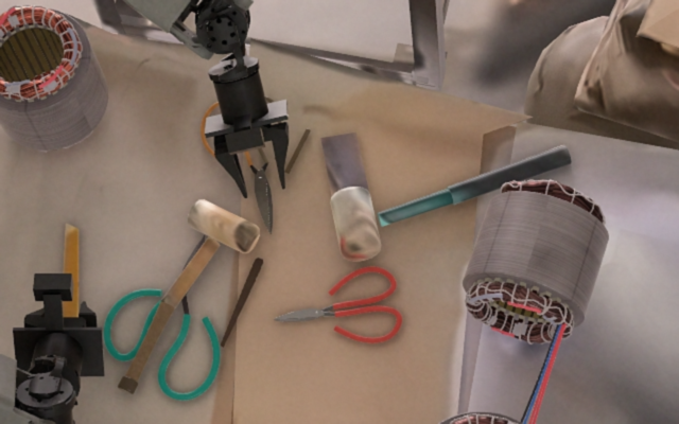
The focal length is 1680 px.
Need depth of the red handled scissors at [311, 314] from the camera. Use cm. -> 202 cm
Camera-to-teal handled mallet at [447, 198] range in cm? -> 205 cm
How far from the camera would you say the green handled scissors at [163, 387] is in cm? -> 199 cm
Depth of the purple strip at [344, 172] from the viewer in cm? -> 210 cm
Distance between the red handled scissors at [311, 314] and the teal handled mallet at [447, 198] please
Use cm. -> 22 cm
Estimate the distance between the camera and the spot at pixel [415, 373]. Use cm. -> 198 cm
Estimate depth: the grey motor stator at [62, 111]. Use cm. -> 204 cm
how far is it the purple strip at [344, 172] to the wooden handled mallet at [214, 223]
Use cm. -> 18 cm
